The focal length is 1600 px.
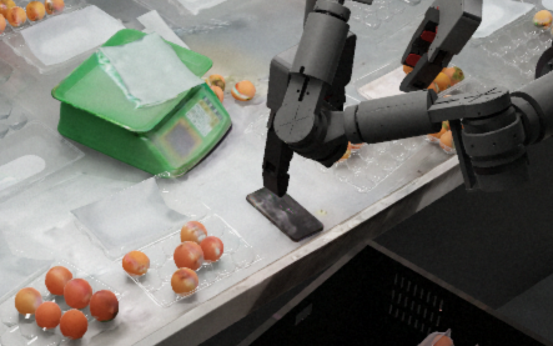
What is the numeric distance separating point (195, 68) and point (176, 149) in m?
0.206

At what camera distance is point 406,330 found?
9.910 feet

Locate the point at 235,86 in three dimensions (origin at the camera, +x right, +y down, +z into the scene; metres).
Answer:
(-0.086, -0.179, 3.339)

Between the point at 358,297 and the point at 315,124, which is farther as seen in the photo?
the point at 358,297

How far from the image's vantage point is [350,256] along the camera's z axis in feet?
9.664

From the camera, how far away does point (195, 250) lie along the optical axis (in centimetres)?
289.9

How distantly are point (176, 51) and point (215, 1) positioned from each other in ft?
1.118

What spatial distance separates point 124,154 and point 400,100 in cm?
74.3

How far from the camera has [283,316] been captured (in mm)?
2815

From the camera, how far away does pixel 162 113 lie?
3.115m

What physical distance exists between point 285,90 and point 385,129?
9.14 inches

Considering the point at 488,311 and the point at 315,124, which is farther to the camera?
the point at 488,311

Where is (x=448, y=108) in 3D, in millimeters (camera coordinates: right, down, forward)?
(275, -104, 2554)

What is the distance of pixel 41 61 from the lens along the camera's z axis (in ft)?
11.090

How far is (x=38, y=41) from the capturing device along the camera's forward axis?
11.281 ft

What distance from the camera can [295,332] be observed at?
9.474ft
